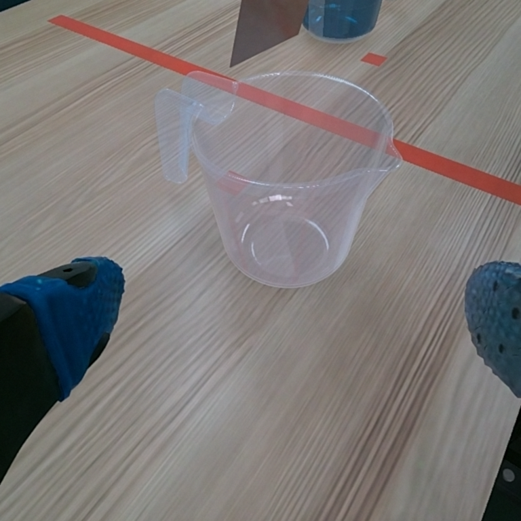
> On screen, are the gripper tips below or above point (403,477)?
Above
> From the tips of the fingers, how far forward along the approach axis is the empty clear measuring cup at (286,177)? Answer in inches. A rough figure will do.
6 inches
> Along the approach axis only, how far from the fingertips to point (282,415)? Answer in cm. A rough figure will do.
2 centimeters
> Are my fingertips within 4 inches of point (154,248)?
No
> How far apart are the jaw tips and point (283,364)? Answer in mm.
109 millimeters
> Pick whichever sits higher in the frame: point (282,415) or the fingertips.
The fingertips
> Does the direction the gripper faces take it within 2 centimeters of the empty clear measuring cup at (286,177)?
No
